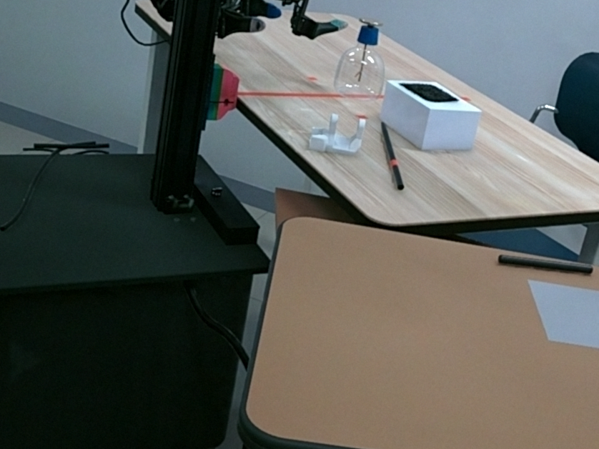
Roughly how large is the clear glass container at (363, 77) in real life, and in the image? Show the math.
True size: about 10.9 cm
Edge pixels: (354, 99), (368, 45)
Size in pixels = sqrt((368 - 354)^2 + (99 - 45)^2) = 56 px
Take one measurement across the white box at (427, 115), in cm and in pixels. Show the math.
True size: about 18.8 cm
Edge pixels: (381, 106), (478, 125)
Size in pixels = sqrt((478 - 381)^2 + (125 - 106)^2) = 99 px
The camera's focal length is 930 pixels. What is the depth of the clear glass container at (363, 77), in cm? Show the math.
Distance from the camera = focal length * true size / size in pixels = 930 * 10.9 / 56 = 181.0 cm
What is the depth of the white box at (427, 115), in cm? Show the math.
Distance from the camera = focal length * true size / size in pixels = 930 * 18.8 / 99 = 176.6 cm
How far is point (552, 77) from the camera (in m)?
2.596
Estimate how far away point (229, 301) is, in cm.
161.8
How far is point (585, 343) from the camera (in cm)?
109.4
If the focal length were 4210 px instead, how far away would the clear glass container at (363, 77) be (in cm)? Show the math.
Distance from the camera = focal length * true size / size in pixels = 4210 * 10.9 / 56 = 819.4 cm
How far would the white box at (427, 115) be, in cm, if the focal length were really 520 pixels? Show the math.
Distance from the camera = focal length * true size / size in pixels = 520 * 18.8 / 99 = 98.7 cm
